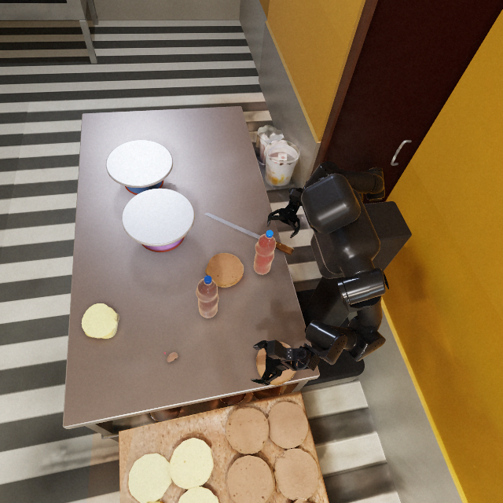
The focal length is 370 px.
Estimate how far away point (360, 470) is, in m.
2.08
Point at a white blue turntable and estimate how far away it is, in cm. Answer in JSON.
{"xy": [137, 177], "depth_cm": 172.0}
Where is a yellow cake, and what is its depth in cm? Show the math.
Position in the image: (183, 468)
Edges: (171, 457), (212, 470)
Size in pixels = sqrt((212 - 171)**2 + (470 - 457)**2) = 43 px
Physical size ~ 15.0 cm
Distance from the camera = focal length * physical size / size in pixels = 370 * 15.0 / 43 = 129.1 cm
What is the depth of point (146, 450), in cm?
132.8
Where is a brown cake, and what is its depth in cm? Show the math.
Position in the image: (251, 472)
Edges: (227, 479), (274, 479)
Size in pixels = 274 - 227 = 47 px
Physical size ~ 16.3 cm
Distance from the camera = focal length * physical size / size in pixels = 370 * 16.3 / 47 = 128.3 cm
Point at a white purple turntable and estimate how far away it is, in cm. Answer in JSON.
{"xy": [174, 216], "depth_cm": 161.8}
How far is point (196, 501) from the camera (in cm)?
123.7
